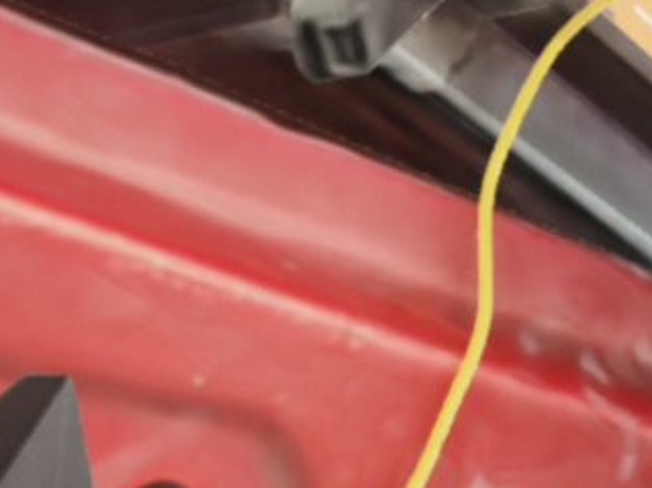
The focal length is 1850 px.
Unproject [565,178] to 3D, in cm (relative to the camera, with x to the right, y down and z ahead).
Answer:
(4.7, -1.3, 36.4)

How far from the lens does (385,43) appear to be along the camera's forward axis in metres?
0.32

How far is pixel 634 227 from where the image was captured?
37.5 centimetres

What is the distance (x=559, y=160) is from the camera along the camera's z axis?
0.36 m

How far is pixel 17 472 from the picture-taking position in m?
0.10

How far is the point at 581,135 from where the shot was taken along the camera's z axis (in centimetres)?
36.6

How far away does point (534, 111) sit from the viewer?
0.36m

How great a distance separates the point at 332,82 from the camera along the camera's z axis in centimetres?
37.5

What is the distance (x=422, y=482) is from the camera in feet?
0.92

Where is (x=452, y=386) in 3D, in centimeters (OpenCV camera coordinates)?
(2.0, 2.2, 28.5)

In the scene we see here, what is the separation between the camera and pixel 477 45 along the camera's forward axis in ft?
1.15
